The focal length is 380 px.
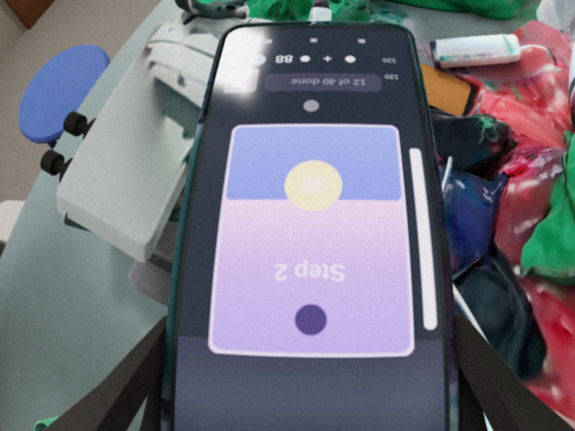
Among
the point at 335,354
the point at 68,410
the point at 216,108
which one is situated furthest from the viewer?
the point at 216,108

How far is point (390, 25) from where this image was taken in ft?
0.46

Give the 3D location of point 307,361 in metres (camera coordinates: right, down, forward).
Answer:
(0.005, 0.038, 0.093)

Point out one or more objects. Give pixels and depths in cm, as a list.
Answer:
- white small bottle (492, 43): 37.3 cm
- black phone (333, 186): 11.3 cm

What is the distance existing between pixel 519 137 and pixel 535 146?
1.9 centimetres

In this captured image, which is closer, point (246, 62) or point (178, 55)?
point (246, 62)

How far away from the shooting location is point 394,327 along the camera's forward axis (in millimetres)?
94

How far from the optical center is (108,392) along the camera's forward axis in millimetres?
73

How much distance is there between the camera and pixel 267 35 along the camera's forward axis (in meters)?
0.14

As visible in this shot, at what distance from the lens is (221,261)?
10.6cm

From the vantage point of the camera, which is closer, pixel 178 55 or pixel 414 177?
pixel 414 177

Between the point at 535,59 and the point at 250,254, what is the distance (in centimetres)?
46.4

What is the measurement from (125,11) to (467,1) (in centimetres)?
170.6

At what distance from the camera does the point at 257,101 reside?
0.13 m

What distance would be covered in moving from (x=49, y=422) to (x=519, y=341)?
0.40 meters

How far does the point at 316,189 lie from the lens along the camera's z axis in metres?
0.11

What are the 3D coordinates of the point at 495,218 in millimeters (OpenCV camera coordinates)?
(172, 1, 283)

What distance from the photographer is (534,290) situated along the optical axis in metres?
0.23
